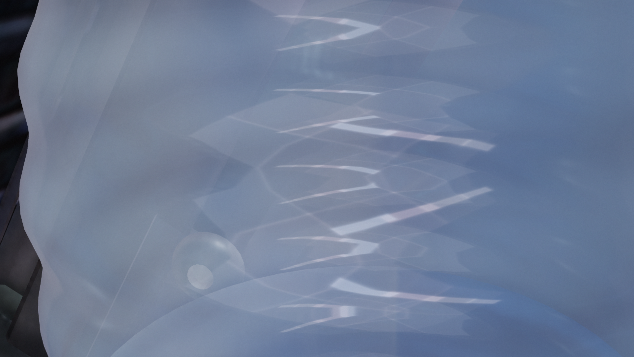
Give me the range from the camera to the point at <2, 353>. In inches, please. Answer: 5.5 in
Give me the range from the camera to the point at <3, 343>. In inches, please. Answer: 5.4 in
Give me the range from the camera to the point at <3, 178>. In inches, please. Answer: 4.7 in
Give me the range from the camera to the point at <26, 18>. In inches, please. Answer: 3.8 in
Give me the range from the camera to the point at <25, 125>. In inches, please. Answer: 4.5 in
